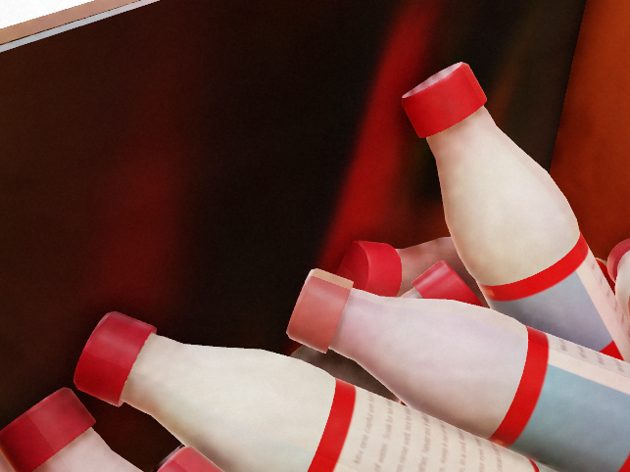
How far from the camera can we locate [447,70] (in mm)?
217

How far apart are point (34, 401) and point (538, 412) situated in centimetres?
14.9

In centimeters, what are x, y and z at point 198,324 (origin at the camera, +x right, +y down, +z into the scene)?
(-4.0, 3.0, 22.0)

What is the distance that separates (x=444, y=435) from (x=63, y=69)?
0.458ft

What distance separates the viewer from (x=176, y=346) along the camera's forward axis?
188mm

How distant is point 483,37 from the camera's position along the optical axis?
0.231 meters

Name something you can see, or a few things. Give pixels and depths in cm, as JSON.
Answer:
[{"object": "boxed white bottle", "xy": [587, 439], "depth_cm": 18.7}]

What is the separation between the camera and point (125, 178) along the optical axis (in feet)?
0.564

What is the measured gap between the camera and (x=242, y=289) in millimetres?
224

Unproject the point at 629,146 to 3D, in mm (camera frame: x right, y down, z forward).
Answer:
(131, -37, 272)

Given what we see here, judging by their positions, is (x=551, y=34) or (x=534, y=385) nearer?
(x=534, y=385)

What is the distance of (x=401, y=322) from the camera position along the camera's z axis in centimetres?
19.8

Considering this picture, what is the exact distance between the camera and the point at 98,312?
0.626 feet

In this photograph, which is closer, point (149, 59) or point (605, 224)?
point (149, 59)

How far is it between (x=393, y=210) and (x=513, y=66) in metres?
0.072

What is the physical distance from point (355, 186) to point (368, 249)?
24 mm

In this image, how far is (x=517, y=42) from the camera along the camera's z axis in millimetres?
245

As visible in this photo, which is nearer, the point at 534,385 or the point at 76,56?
the point at 76,56
